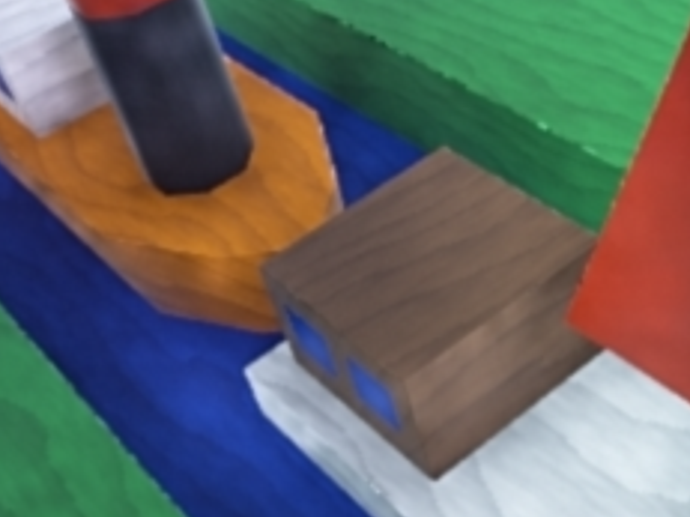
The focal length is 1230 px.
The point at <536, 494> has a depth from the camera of 12.8 cm.
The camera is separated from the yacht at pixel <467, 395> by 12.9 cm.
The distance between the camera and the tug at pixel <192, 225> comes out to 17.9 cm.
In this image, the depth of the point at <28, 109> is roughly 20.3 cm.
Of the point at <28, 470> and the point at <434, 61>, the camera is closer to the point at <28, 470>.
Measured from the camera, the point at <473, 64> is 18.9 cm away.
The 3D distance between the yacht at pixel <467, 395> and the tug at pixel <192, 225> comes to 6.3 cm.
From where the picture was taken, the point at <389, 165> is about 20.9 cm away.
